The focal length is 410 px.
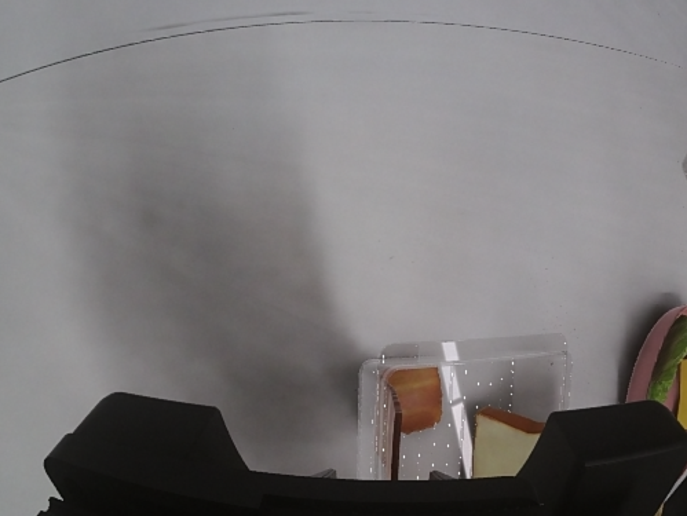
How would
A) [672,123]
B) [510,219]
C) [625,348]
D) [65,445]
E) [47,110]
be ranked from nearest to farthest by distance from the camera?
1. [65,445]
2. [47,110]
3. [510,219]
4. [625,348]
5. [672,123]

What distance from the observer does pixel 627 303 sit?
0.323 meters

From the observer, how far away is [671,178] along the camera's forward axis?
37.3cm

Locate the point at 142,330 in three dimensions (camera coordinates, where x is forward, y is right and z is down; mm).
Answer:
(203, -110, 40)

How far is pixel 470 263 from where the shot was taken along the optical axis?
0.879ft

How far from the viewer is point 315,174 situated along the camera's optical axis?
239 millimetres

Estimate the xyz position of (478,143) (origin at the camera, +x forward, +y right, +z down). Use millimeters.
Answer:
(278, 98, -84)

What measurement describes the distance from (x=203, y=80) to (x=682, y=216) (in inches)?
20.62

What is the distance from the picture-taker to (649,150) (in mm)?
360

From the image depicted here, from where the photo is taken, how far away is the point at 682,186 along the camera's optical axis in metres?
0.383

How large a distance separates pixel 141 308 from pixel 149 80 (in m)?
0.133

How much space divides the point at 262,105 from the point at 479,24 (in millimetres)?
202

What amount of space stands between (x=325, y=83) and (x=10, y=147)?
0.204 m

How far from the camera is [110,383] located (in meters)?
0.194

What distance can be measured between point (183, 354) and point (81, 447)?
180 millimetres

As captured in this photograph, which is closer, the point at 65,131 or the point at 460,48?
the point at 65,131

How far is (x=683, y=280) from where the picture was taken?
14.45 inches

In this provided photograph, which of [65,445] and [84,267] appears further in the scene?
[84,267]

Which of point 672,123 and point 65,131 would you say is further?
point 672,123

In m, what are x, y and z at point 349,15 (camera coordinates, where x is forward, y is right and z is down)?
(0.254, 0.001, -0.171)

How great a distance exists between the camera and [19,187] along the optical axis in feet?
0.603

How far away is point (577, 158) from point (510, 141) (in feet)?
0.270

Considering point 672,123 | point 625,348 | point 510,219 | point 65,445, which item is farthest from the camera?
point 672,123
